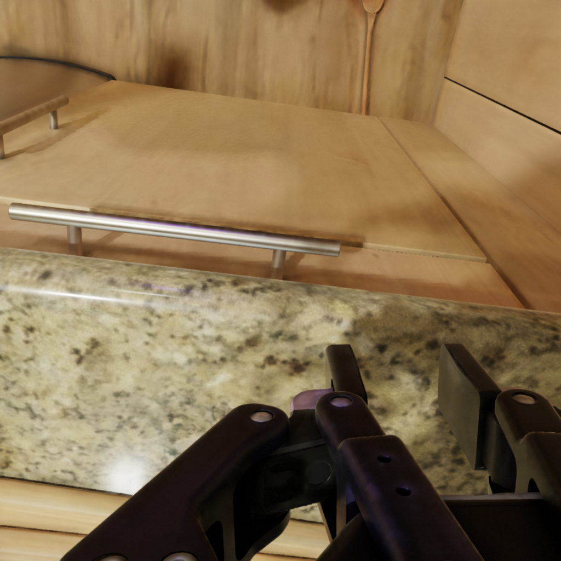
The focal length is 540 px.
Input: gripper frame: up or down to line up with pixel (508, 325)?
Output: Down
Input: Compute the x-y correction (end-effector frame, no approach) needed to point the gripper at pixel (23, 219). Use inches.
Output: 7.6 inches to the left; 1.0 inches up
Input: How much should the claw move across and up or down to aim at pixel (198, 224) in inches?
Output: 3.4 inches to the left; 0.8 inches up
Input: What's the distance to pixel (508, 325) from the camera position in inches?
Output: About 10.8 inches
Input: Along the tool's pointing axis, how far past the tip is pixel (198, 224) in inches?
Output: About 6.7 inches
